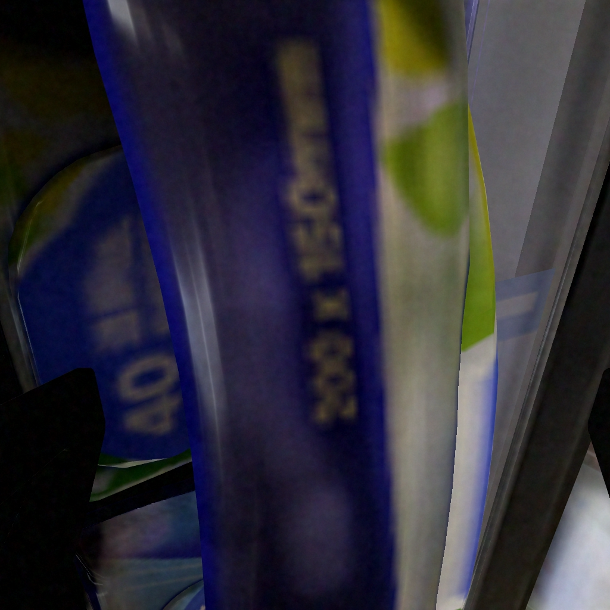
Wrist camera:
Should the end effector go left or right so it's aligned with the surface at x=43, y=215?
Left.
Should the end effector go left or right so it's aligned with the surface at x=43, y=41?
Left.
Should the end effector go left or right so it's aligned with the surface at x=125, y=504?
Left.
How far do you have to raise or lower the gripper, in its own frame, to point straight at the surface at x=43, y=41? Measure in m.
Up: 0.053m.
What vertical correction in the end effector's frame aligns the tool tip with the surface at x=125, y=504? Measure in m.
Down: 0.152m.
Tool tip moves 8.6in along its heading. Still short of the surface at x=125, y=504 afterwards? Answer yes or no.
No.
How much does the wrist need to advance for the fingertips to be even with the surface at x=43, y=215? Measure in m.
0.046m.
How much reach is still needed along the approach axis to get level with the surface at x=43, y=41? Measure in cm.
6.1cm.
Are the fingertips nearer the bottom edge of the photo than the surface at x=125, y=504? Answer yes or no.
No.
